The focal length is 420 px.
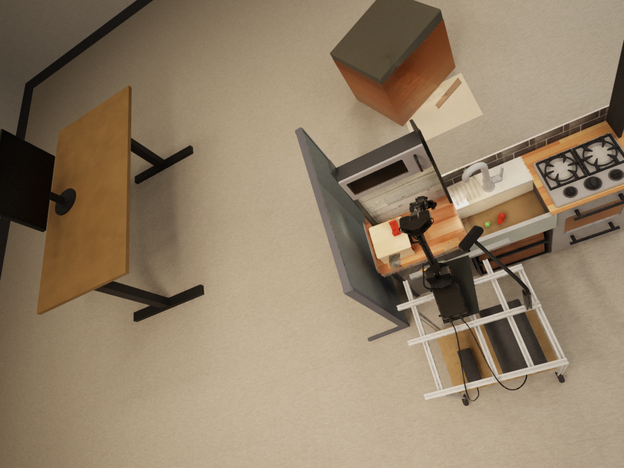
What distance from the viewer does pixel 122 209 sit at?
99.83 inches

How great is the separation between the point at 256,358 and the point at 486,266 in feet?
5.09

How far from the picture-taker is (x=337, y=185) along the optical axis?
2.13 m

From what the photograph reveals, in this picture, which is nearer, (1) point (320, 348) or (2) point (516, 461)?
(2) point (516, 461)

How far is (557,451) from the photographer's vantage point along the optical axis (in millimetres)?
1767

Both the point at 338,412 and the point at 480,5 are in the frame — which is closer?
the point at 338,412

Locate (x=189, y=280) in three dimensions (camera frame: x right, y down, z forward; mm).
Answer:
(-900, 340, 3078)

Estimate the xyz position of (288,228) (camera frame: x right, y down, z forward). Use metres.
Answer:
(-0.157, -0.035, 2.827)

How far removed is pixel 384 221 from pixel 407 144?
1.784 feet

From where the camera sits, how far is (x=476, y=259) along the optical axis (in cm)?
200.9

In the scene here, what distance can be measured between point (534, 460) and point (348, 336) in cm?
102.2

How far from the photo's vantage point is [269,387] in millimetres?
2481

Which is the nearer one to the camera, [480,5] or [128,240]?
[128,240]

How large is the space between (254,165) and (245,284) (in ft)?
3.10

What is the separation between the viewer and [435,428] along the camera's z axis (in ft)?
6.58

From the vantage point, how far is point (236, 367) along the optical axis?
8.637 feet

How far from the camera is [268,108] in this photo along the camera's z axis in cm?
334.1
